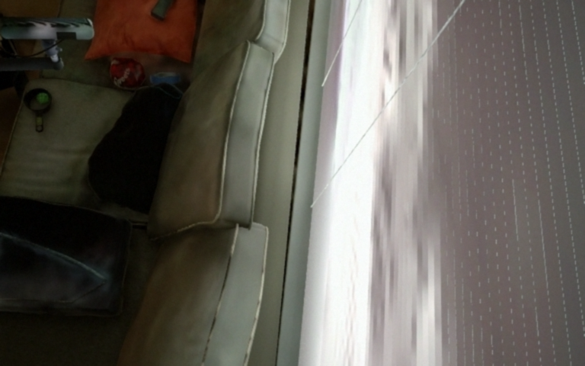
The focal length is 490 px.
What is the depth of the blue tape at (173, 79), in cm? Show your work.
Actual size ≈ 10.6 cm
Opposite edges: (150, 78), (180, 78)
Size in the image = 180 - 150 = 30 px
Depth = focal length * actual size / size in the image = 490 * 10.6 / 30 = 173.1 cm
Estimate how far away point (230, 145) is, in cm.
128.9
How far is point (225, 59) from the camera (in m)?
1.452
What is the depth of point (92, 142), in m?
1.682
